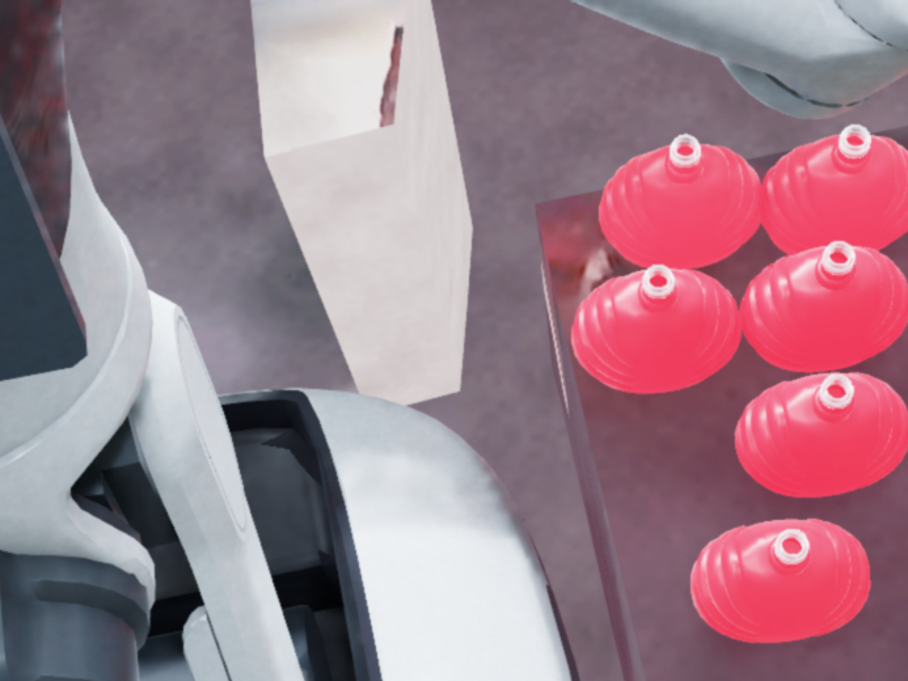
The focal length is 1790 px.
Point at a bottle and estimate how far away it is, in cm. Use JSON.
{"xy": [790, 589], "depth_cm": 130.4}
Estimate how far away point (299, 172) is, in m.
1.390
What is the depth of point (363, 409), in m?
1.572
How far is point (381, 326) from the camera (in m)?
1.702
